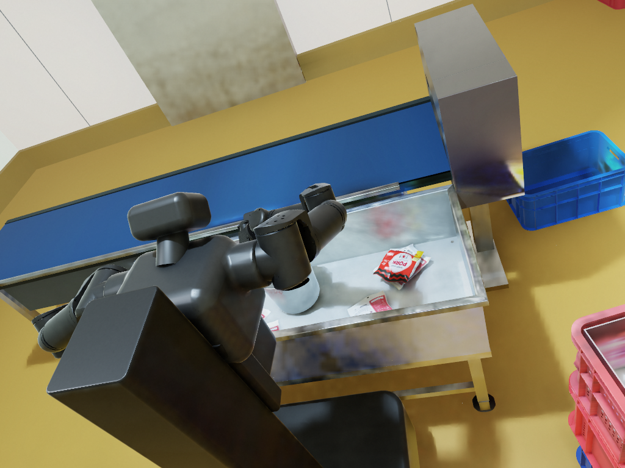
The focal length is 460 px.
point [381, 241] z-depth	1.7 m
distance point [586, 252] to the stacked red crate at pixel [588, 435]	1.1 m
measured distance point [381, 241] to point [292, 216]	0.9 m
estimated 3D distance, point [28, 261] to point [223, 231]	1.0 m
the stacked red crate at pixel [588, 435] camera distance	1.2 m
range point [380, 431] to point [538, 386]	0.7 m
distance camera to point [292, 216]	0.9 m
